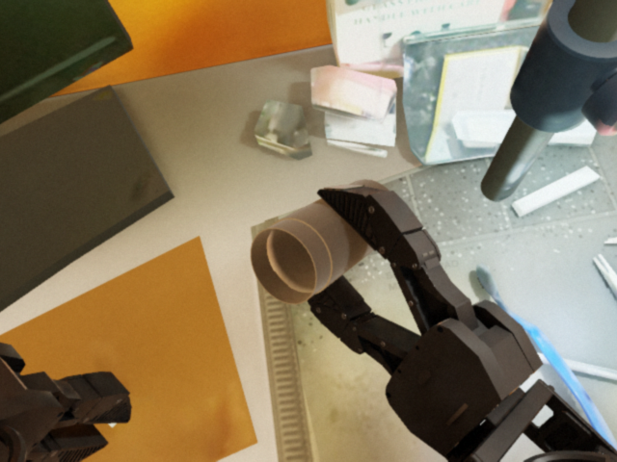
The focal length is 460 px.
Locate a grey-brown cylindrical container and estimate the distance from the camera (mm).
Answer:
[323, 235], 306 mm

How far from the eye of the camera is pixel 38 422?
0.854 ft

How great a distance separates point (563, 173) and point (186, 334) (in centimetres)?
39.9

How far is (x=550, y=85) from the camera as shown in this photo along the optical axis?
11.04 inches

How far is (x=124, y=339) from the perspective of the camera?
0.444 m

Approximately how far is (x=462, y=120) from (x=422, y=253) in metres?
0.226

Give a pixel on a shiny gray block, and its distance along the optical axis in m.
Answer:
(286, 139), 0.476 m

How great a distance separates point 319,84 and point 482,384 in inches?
13.44

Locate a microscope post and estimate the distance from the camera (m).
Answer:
(506,175), 0.404 m

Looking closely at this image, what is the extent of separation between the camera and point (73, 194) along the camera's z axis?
1.608ft

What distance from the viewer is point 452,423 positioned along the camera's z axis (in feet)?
0.876

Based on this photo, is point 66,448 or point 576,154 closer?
point 66,448

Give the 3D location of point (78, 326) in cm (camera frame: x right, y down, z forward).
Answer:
(-22.0, 9.2, 45.3)

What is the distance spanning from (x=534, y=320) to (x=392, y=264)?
19.3cm

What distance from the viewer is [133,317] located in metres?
0.451

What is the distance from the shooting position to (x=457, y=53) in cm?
46.5

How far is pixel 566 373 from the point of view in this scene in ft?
1.216

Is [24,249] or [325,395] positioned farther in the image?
[24,249]

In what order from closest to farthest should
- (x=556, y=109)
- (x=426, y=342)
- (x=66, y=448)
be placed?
(x=426, y=342)
(x=556, y=109)
(x=66, y=448)

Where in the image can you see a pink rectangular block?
[328,89]

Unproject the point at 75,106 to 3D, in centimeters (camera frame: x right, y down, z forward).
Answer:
(-26.2, -14.0, 53.2)
